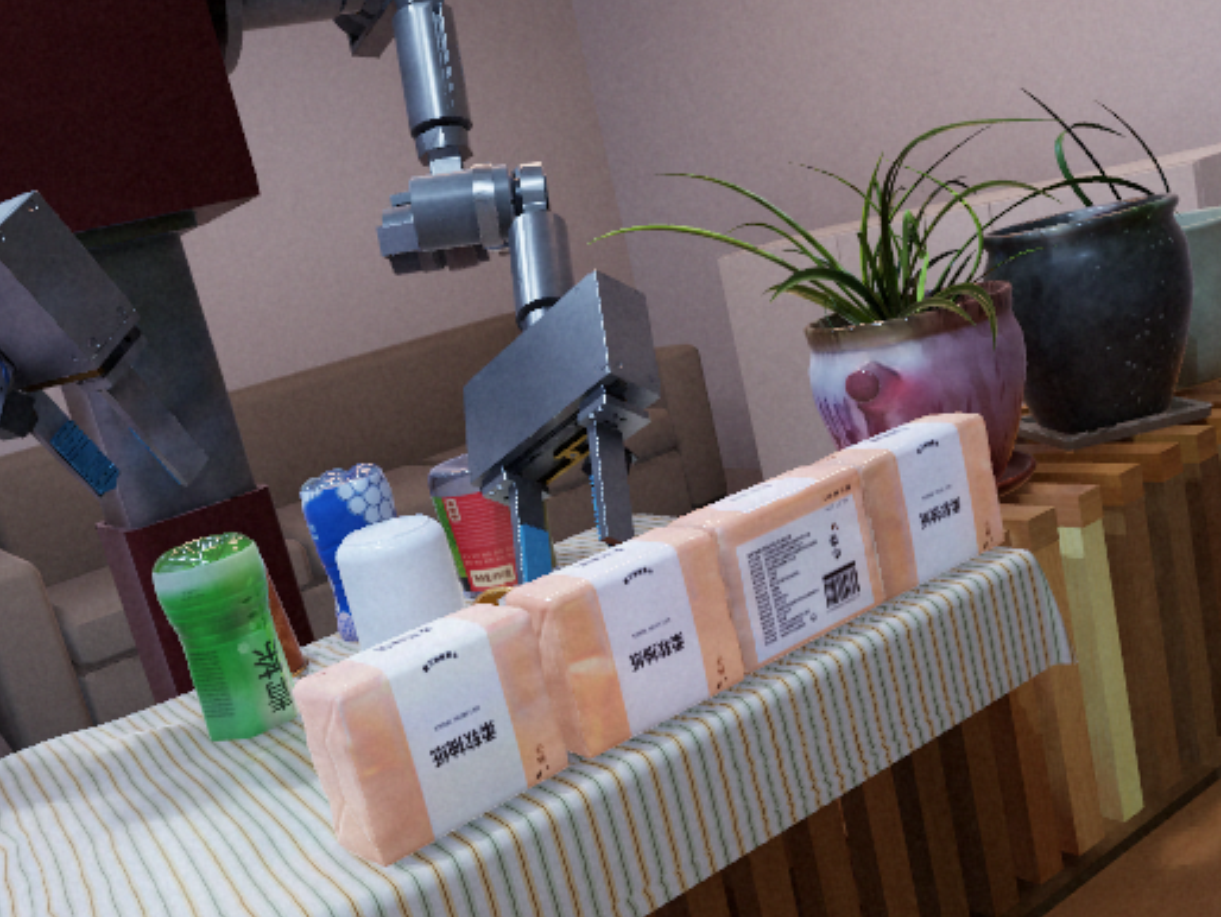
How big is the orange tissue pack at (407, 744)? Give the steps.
Real size ≈ 11.5 cm
Edges: (321, 782), (546, 685)
Apparent size = √((546 - 321)² + (782 - 685)²) = 245 px
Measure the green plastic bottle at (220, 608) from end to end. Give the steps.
Real size ≈ 13.2 cm
Edges: (195, 539), (266, 731)
Apparent size = √((266 - 195)² + (731 - 539)²) = 205 px
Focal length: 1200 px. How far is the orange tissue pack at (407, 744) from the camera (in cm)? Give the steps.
Distance from the camera = focal length · real size / apparent size = 1200 · 11.5 / 245 = 56.3 cm
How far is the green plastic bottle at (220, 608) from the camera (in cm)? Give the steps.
Distance from the camera = focal length · real size / apparent size = 1200 · 13.2 / 205 = 77.3 cm
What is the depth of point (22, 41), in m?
0.955
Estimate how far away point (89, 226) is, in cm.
99.0
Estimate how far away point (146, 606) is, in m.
1.072
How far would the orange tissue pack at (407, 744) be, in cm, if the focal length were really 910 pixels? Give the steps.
Distance from the camera = focal length · real size / apparent size = 910 · 11.5 / 245 = 42.7 cm
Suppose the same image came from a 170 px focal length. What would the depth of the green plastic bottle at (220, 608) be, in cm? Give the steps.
Distance from the camera = focal length · real size / apparent size = 170 · 13.2 / 205 = 10.9 cm
